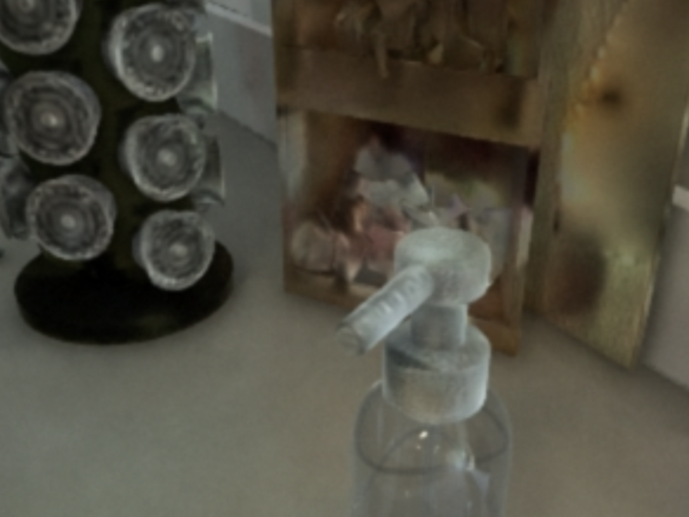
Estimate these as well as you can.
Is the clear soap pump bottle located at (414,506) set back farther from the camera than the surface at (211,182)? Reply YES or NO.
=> NO
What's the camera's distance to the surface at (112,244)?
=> 51.5 cm
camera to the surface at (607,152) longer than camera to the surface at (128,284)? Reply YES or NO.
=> NO
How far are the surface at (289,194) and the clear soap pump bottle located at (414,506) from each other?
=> 32.5 cm
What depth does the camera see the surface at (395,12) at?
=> 47.3 cm
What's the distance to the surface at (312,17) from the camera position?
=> 52.6 cm
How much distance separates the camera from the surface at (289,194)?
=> 54.6 cm
